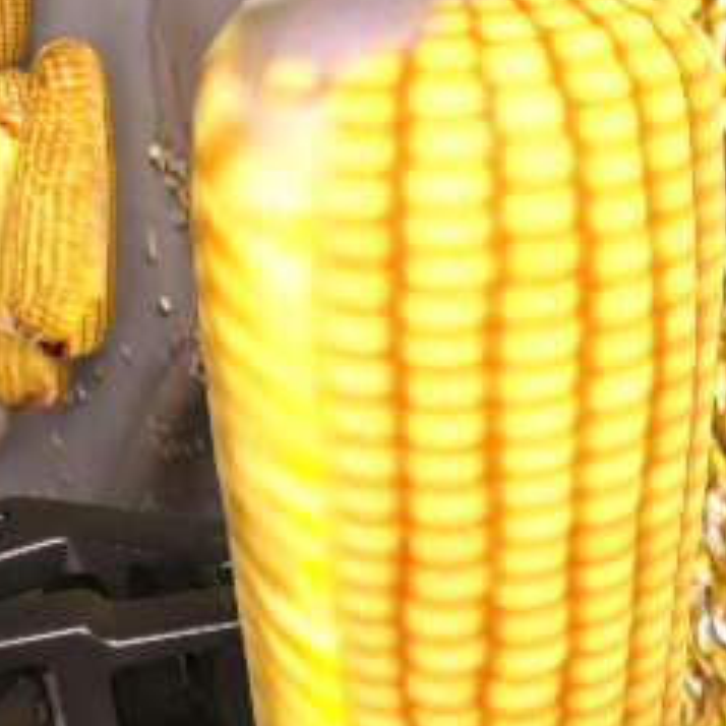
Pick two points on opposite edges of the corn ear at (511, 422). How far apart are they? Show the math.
Real size ≈ 5.4 cm
Edge pixels: (211, 422), (710, 422)
Size in the image = 710 − 211 = 499 px
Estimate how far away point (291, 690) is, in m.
0.164
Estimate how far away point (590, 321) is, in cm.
14.0
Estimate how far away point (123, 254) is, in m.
0.751
